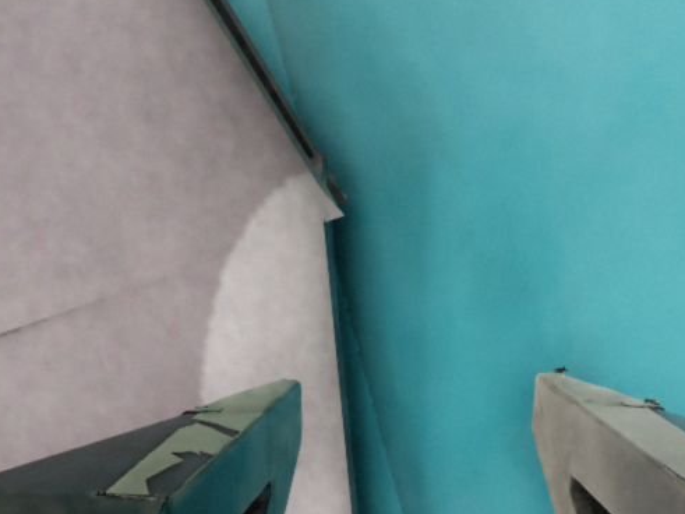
* **farther target (pixel (615, 461), pixel (402, 377)):** pixel (402, 377)
* **pixel (419, 175) depth (from camera) (cm):** 20.1
* **distance camera to pixel (64, 91) (cm):** 18.4
* **sensor-to-pixel (350, 23) distance (cm):** 20.2
* **depth to pixel (554, 94) (cm):** 20.1
